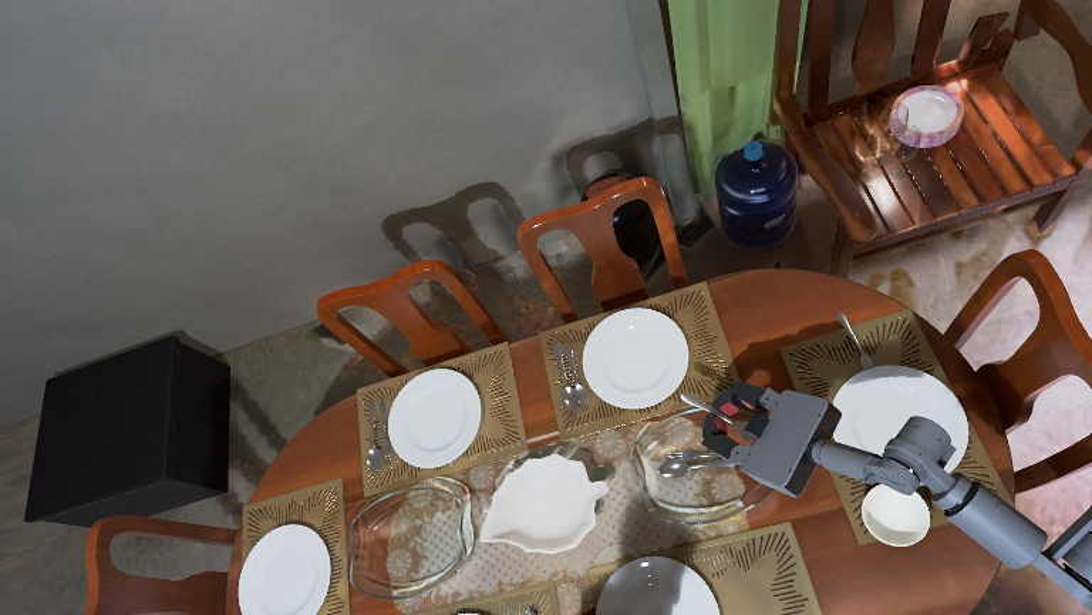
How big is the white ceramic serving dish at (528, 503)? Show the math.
True size ≈ 24.8 cm
Opposite edges: (496, 489), (595, 524)
Size in pixels = sqrt((595 - 496)^2 + (524 - 489)^2) = 105 px
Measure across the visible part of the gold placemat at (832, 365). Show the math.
True size ≈ 16.0 cm
Opposite edges: (792, 380), (861, 356)
Size in pixels = sqrt((861 - 792)^2 + (380 - 356)^2) = 73 px
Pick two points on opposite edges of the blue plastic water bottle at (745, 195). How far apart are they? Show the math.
True size ≈ 27.7 cm
Opposite edges: (716, 195), (797, 195)
Size in pixels = 797 - 716 = 81 px
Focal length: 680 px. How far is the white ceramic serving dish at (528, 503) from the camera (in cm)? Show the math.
Depth = focal length * true size / size in pixels = 680 * 24.8 / 105 = 160.6 cm
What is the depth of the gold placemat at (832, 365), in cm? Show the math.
Depth = focal length * true size / size in pixels = 680 * 16.0 / 73 = 149.0 cm
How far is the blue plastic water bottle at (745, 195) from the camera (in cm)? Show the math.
Depth = focal length * true size / size in pixels = 680 * 27.7 / 81 = 232.5 cm
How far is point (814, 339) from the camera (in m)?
1.573
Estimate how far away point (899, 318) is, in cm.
153.9
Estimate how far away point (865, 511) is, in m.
1.364
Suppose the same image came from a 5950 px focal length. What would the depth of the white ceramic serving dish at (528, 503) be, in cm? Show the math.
Depth = focal length * true size / size in pixels = 5950 * 24.8 / 105 = 1405.3 cm
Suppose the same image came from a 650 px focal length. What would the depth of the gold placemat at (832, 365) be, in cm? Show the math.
Depth = focal length * true size / size in pixels = 650 * 16.0 / 73 = 142.5 cm
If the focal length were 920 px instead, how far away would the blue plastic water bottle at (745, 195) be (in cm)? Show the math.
Depth = focal length * true size / size in pixels = 920 * 27.7 / 81 = 314.6 cm
